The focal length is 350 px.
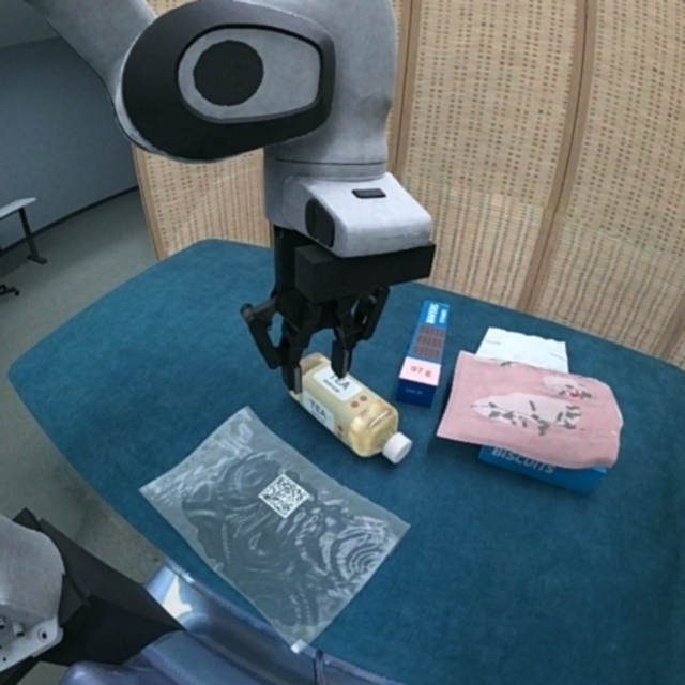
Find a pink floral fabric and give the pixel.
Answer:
(581, 421)

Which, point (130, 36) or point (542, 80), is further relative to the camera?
point (542, 80)

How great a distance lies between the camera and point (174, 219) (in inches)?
41.43

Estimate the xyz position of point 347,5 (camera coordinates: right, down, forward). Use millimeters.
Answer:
(3, -186, 129)

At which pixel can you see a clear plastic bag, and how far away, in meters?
(265,497), 0.322 meters

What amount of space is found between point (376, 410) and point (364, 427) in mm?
27

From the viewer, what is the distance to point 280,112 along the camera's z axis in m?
0.140

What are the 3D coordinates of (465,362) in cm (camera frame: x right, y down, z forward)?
(17.8, 2.9, 48.6)

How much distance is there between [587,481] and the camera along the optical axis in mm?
349

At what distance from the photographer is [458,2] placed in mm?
590

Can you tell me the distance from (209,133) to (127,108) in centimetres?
4.4

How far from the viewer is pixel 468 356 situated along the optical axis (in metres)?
0.496

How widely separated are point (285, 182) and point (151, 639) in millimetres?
659

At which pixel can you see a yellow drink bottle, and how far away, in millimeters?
[353,408], 407 millimeters

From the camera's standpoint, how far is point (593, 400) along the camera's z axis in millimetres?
380

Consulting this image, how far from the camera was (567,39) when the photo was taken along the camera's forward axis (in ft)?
1.715

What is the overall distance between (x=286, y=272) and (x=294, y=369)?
0.331 ft

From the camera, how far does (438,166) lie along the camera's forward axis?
916mm

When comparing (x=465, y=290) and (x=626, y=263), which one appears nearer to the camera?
(x=626, y=263)

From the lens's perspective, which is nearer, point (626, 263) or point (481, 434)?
point (481, 434)
